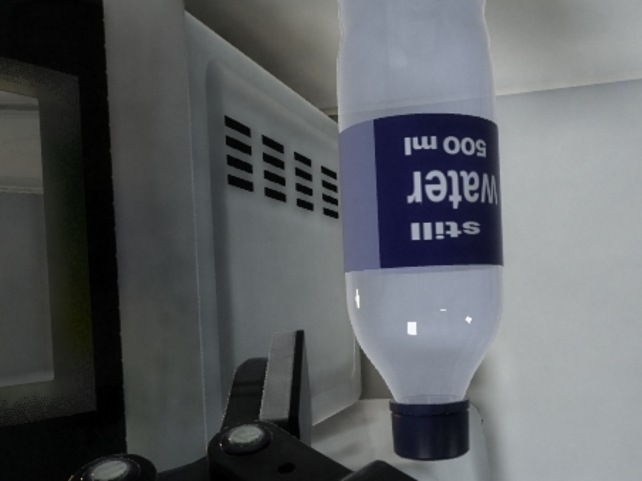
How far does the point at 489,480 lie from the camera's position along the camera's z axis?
21.60 inches

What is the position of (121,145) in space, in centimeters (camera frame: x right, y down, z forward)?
(-7.9, -3.7, 30.2)

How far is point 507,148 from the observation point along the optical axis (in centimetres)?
56.8

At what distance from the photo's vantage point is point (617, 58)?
0.51 meters

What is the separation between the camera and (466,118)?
0.25m

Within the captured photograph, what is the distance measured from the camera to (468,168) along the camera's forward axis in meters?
0.25

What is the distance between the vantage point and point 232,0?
401mm

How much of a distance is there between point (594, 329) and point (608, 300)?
2.5cm

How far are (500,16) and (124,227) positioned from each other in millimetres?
258

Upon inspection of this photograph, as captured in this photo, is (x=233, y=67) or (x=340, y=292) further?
(x=340, y=292)

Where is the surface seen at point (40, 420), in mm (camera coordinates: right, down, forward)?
(-100, 65, 260)

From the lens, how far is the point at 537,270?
1.814 feet

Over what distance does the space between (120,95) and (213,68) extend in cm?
8.2

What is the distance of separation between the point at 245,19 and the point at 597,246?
1.006ft

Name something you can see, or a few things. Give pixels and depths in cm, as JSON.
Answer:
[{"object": "water bottle", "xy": [398, 80], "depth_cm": 25.2}]

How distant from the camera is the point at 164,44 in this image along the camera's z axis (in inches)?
12.82
